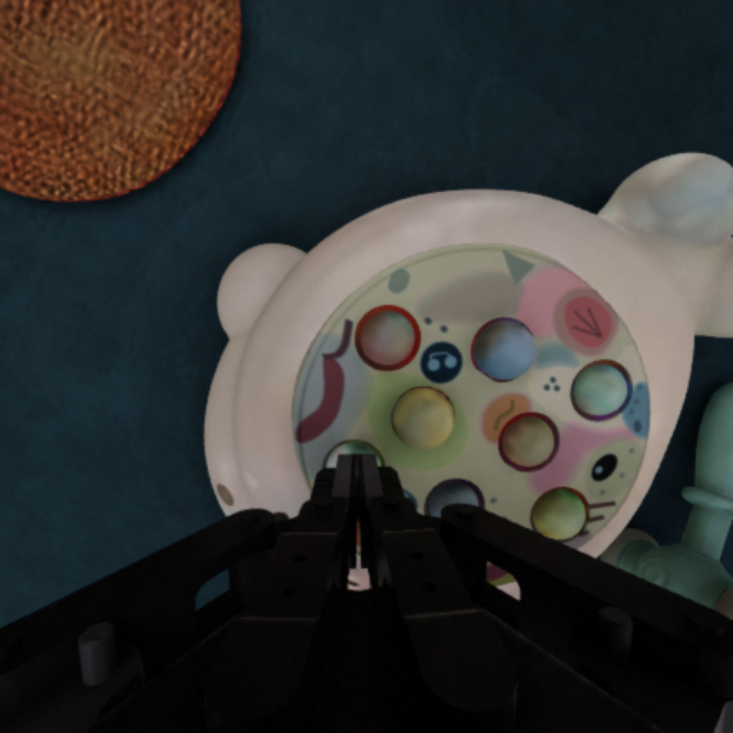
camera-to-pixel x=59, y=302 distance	0.201 m
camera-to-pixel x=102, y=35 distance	0.180 m
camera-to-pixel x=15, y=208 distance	0.194 m
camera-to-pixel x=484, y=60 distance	0.193 m
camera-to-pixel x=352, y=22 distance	0.188 m
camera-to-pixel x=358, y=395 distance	0.164 m
